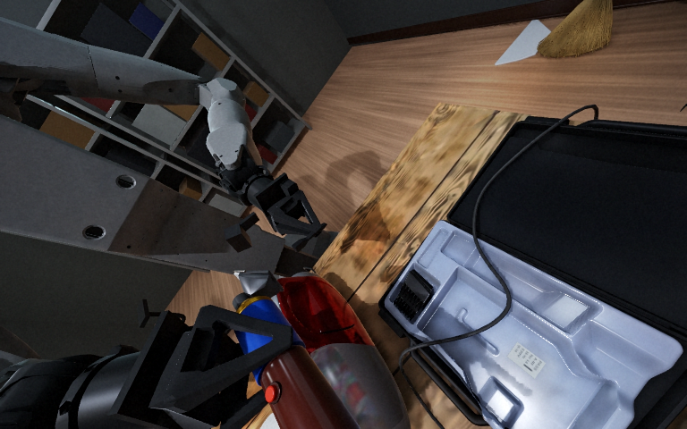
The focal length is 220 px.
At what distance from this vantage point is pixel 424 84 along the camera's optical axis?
1.70 metres

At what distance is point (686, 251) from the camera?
25.4 cm

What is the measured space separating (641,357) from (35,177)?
0.92 m

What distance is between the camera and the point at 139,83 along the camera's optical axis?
21.97 inches

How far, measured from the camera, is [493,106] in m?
1.28

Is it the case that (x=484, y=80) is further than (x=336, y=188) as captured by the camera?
No

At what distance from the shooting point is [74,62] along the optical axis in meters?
0.48

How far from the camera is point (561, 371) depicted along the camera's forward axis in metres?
0.28

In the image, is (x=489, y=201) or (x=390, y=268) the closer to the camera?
(x=489, y=201)

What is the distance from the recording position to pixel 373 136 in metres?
1.82

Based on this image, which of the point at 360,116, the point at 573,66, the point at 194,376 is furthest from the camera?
the point at 360,116

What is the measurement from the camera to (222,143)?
0.46 meters

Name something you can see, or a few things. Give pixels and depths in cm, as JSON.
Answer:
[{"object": "straw broom", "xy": [594, 27], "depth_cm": 103.5}, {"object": "black comb attachments", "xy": [412, 285], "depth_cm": 39.8}]

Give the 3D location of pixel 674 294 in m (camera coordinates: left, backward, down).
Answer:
(-0.373, -0.248, 0.090)

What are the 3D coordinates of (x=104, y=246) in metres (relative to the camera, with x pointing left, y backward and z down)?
(0.511, -0.468, 0.068)

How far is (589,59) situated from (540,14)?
18.77 inches

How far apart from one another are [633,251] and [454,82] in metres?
1.63

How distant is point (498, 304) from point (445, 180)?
0.26m
